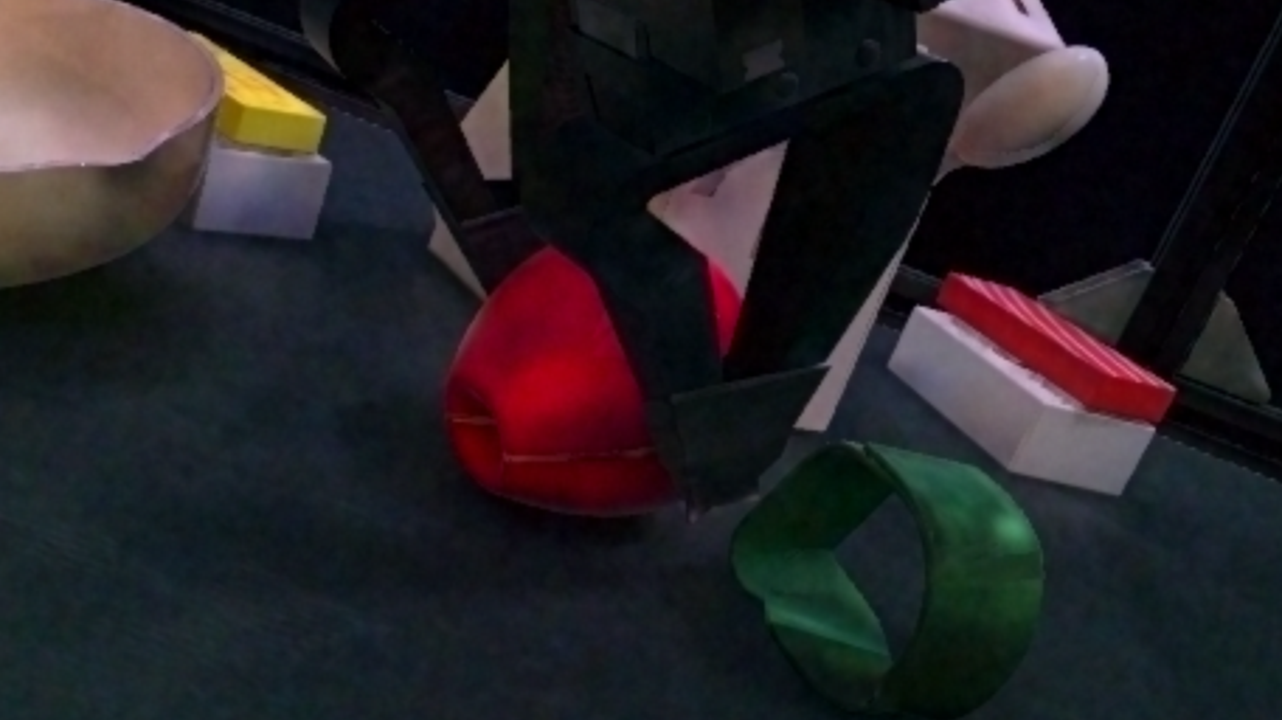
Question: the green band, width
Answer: 4.9 cm

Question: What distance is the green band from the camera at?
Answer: 23.5 cm

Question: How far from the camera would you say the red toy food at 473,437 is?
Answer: 25.2 cm

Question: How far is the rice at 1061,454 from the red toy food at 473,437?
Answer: 19.7 cm

